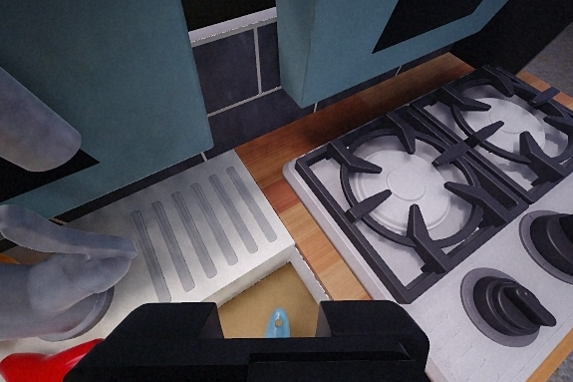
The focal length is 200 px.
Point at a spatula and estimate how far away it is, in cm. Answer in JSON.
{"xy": [270, 332], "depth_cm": 13.4}
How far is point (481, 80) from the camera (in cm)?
21.0
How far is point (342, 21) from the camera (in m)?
0.107
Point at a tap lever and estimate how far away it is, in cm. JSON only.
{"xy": [103, 259], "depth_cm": 11.2}
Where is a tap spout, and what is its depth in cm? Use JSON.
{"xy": [39, 140], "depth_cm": 5.3}
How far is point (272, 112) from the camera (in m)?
0.191
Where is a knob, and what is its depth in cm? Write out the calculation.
Pixel: (564, 252)
Opposite edges: (564, 213), (564, 273)
Size in the image = 273 - 213 = 60 px
Real size ~ 4.5 cm
Distance = focal length * real size / size in the image = 200 * 4.5 / 60 = 15.0 cm
